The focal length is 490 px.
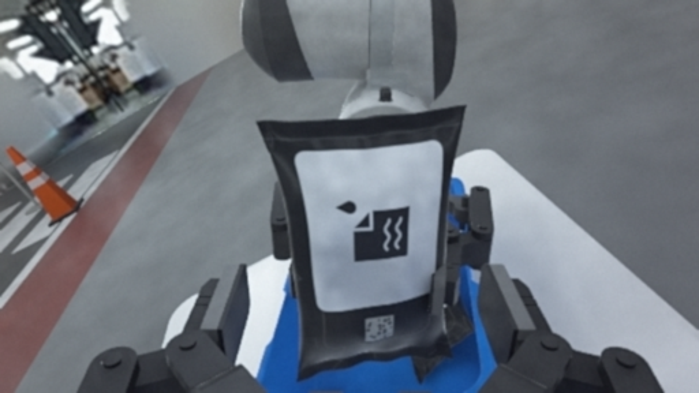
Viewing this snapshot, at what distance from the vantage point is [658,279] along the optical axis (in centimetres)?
141.6

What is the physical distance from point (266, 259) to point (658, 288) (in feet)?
3.83

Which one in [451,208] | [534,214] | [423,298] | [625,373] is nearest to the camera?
[625,373]

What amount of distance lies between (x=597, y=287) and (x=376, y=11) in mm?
335

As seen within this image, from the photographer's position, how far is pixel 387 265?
0.704 ft

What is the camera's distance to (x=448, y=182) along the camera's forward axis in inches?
8.55

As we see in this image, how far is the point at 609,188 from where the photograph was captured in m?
1.81

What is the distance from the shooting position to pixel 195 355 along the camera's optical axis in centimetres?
13.3

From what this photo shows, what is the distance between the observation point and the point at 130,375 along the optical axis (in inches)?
4.98

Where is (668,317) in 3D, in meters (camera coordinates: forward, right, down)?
(0.420, 0.273, 0.103)

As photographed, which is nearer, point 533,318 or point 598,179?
point 533,318

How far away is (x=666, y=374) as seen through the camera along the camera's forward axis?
0.38m

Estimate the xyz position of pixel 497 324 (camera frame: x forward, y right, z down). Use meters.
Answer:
(0.159, 0.048, 0.041)

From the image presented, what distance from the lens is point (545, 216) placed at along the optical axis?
59.5cm

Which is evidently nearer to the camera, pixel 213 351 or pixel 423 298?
pixel 213 351

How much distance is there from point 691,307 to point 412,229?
142.9cm

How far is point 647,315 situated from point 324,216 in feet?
1.21
